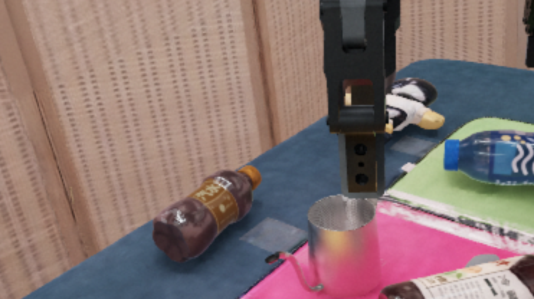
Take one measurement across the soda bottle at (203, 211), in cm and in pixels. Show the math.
Actual span ~ 5.2 cm
Opposite edges: (188, 194), (220, 231)
Span in pixels = sqrt((220 - 188)**2 + (231 - 194)**2) = 49 px
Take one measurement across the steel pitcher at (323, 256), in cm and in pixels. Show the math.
Actual span ~ 9.2 cm
Opposite edges: (323, 198), (323, 293)
Span in pixels = 293 - 198 = 95 px
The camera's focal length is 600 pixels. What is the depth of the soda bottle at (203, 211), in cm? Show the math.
Depth = focal length * actual span / span in pixels = 600 * 5.2 / 49 = 63.7 cm
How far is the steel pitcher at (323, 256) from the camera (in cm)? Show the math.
Depth = focal length * actual span / span in pixels = 600 * 9.2 / 95 = 58.1 cm
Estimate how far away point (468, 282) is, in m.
0.47
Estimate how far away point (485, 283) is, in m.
0.47
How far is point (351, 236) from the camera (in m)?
0.54
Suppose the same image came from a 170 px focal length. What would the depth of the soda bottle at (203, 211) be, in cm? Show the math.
Depth = focal length * actual span / span in pixels = 170 * 5.2 / 49 = 18.0 cm
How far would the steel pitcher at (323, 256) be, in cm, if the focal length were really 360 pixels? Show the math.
Depth = focal length * actual span / span in pixels = 360 * 9.2 / 95 = 34.9 cm
